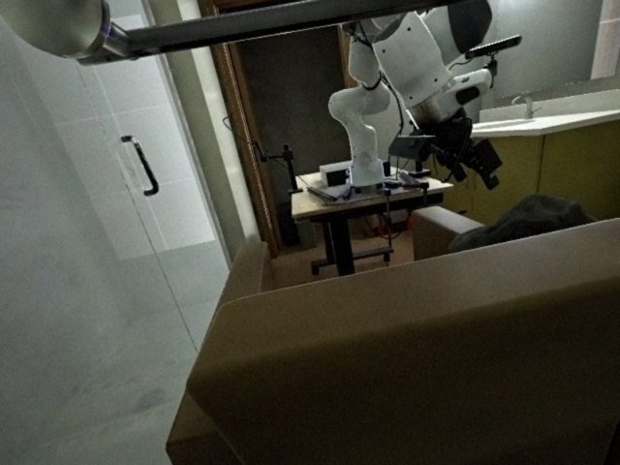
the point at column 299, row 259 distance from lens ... 242.6 centimetres
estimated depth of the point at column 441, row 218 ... 86.3 centimetres
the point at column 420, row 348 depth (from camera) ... 23.8 centimetres
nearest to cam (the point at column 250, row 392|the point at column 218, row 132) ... The point at column 250, row 392
